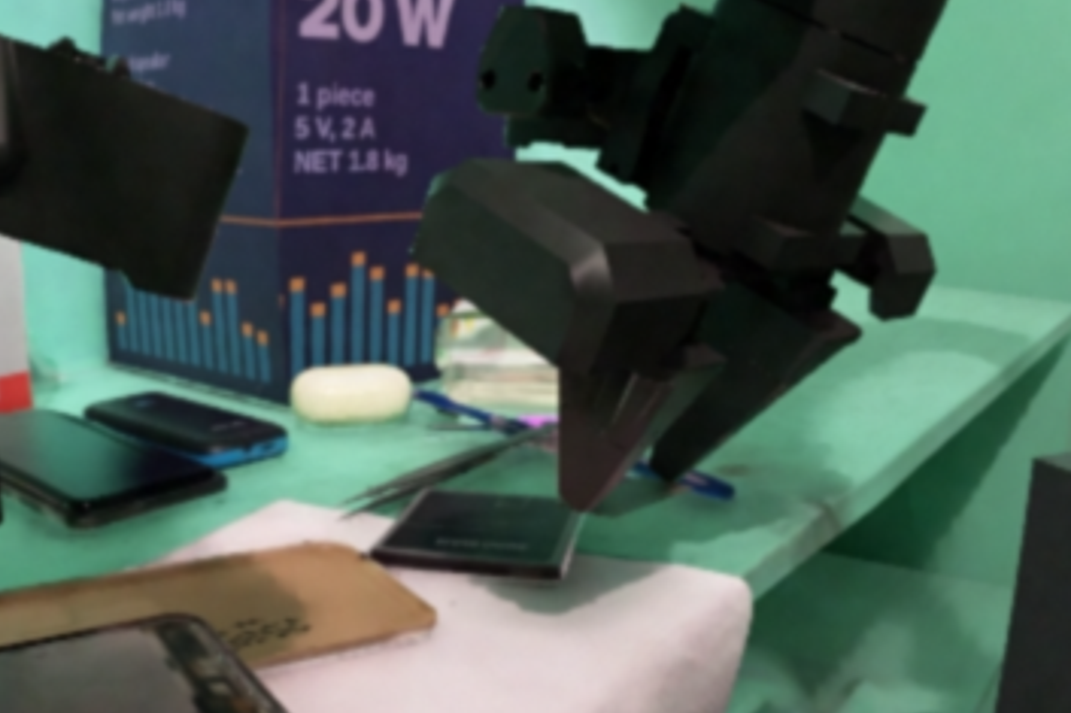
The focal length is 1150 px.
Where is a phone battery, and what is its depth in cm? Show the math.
Position in the image: (429, 544)
Edge pixels: (391, 526), (576, 540)
Size in pixels = √((576 - 391)² + (540 - 526)²) = 186 px
Physical size ≈ 6.4 cm
Distance = focal length × physical size / size in pixels = 1150 × 6.4 / 186 = 39.6 cm
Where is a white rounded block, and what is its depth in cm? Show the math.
Position in the image: (377, 386)
Edge pixels: (291, 395), (411, 395)
Size in pixels = 411 - 291 = 120 px
Physical size ≈ 5.9 cm
Distance = focal length × physical size / size in pixels = 1150 × 5.9 / 120 = 56.5 cm
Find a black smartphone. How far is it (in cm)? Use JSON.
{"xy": [98, 483], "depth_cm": 39.6}
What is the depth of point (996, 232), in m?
1.253
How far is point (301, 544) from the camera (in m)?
0.366
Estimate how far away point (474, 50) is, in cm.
61.9
